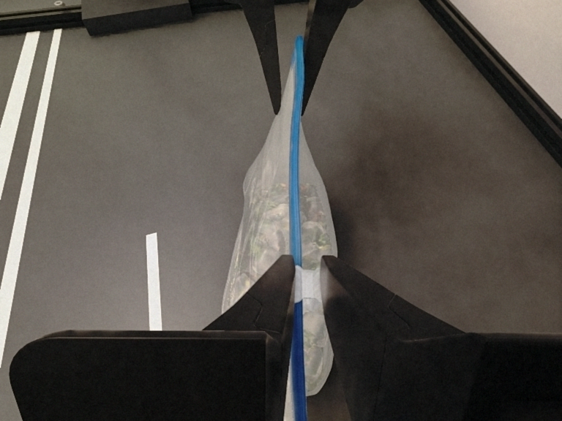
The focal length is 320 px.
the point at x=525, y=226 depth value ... 11.7 inches
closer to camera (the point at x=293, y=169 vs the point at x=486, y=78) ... the point at x=293, y=169
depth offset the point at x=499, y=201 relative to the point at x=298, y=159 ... 6.8 inches
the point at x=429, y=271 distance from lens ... 10.8 inches
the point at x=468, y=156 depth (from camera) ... 13.4 inches
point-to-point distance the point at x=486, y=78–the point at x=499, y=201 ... 7.3 inches
